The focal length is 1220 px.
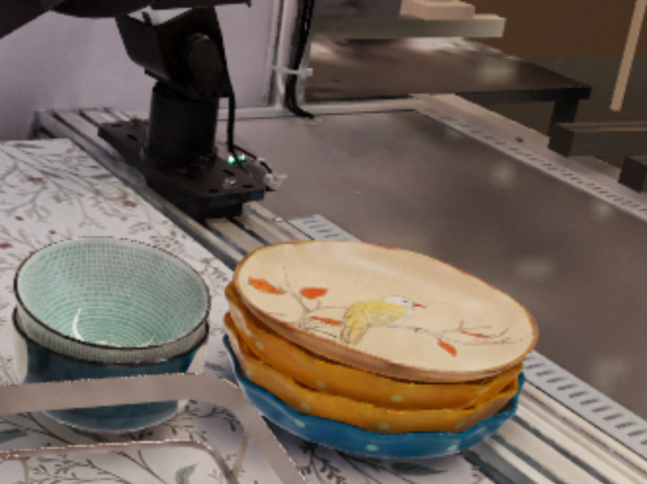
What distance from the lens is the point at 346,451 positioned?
729 millimetres

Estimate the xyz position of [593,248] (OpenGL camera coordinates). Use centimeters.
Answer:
(25.1, -0.7, -114.0)

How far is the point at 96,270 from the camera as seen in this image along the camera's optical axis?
2.485 ft

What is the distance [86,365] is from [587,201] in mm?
735

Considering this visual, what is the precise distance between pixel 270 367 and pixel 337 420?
51 mm

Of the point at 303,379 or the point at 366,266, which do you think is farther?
the point at 366,266

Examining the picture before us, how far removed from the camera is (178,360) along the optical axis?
26.95 inches

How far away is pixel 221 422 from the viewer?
74.7 centimetres

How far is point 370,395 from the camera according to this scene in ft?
2.313

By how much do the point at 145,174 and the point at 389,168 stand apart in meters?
0.281

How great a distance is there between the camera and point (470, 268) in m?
1.049

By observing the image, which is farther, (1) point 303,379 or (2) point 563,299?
(2) point 563,299

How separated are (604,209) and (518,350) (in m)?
0.529

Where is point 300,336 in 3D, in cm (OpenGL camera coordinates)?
(-1.4, -5.5, -70.7)

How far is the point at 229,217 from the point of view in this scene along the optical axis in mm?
1076

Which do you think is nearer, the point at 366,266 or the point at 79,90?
the point at 366,266

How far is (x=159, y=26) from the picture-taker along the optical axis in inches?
40.78
